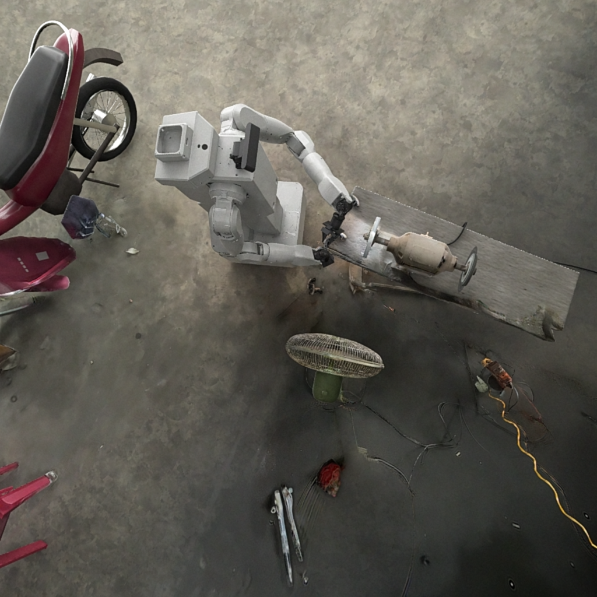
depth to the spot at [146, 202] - 2.83 m
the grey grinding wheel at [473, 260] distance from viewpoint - 1.81 m
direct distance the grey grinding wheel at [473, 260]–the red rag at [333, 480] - 1.56 m
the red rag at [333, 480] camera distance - 2.44 m
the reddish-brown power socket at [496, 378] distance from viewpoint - 2.24 m
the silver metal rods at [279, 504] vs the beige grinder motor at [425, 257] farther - The silver metal rods
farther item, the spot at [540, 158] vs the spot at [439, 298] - The spot at [540, 158]
